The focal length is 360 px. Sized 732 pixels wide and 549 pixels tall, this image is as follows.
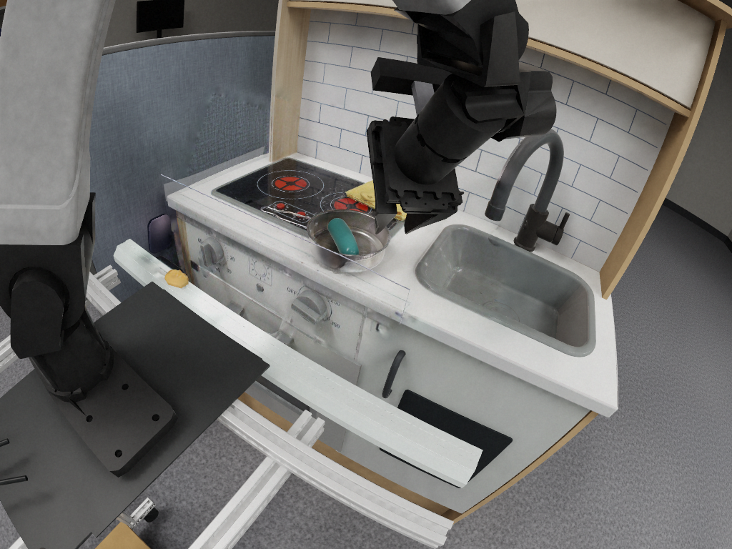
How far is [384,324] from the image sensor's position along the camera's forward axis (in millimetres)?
408

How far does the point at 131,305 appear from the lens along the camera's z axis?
30.7cm

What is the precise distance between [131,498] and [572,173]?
0.618 meters

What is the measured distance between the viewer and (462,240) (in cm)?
53.4

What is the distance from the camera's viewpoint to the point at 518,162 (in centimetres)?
36.8

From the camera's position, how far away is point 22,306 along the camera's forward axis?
0.138 metres

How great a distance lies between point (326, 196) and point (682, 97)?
0.519 m

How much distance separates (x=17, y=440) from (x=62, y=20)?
0.297 meters

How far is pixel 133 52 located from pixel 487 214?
0.550 m

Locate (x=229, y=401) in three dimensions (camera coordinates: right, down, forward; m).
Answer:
(-0.105, 0.098, 0.253)

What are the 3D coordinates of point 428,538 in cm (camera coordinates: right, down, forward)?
(4.2, 17.8, 19.5)

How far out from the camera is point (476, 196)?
553 mm

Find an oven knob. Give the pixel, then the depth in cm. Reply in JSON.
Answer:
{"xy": [312, 307], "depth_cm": 43.2}

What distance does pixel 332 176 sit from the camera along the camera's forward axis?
23.57 inches

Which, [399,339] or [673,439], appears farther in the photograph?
[673,439]

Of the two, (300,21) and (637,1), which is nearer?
(637,1)

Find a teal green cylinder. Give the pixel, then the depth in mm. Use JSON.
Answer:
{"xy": [344, 235], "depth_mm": 412}

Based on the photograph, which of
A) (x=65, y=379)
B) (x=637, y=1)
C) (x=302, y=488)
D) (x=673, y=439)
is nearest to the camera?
(x=65, y=379)

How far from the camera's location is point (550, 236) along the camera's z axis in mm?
482
